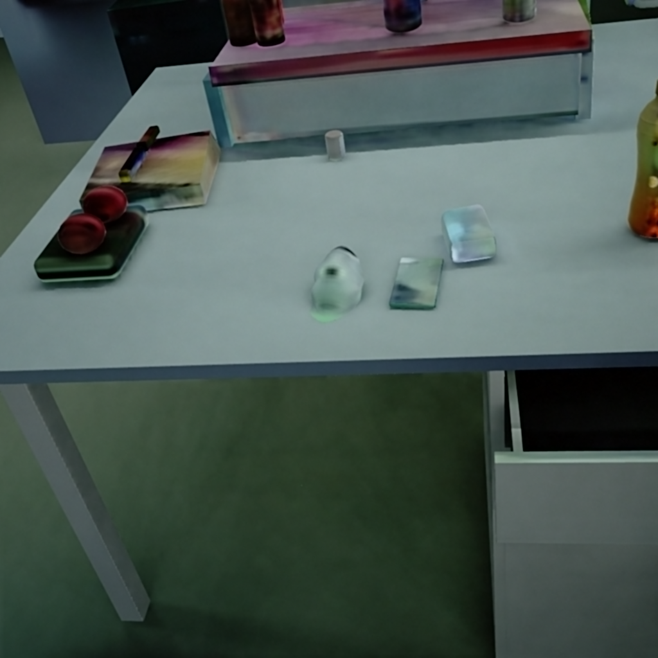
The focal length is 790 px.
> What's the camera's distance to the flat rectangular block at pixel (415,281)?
1110 mm
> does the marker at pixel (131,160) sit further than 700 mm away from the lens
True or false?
true
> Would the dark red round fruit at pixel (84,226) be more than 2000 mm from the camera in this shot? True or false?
false
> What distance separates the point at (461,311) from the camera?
1052 mm
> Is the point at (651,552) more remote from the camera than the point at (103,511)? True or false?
false
